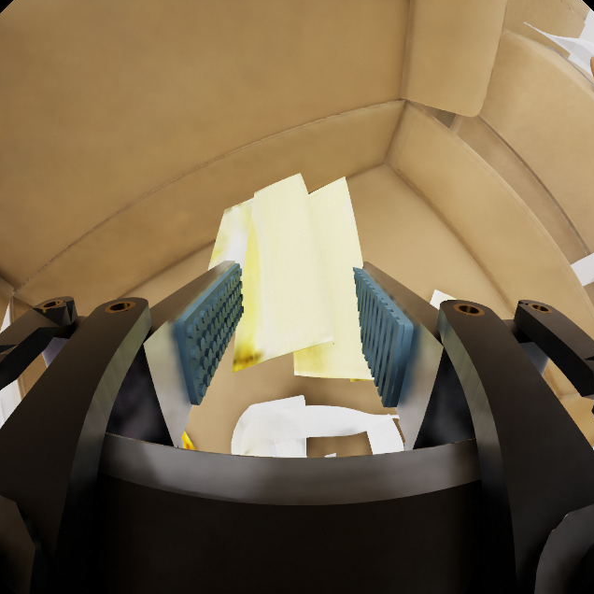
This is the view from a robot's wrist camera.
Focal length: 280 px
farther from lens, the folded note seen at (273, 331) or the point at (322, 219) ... the point at (322, 219)
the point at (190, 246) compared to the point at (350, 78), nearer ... the point at (350, 78)
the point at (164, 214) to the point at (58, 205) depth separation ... 5.9 centimetres
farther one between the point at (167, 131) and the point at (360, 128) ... the point at (360, 128)
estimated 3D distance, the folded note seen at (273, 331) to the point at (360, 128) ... 20.2 centimetres
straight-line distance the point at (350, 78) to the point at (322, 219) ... 13.2 centimetres
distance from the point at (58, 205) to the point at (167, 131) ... 8.1 centimetres
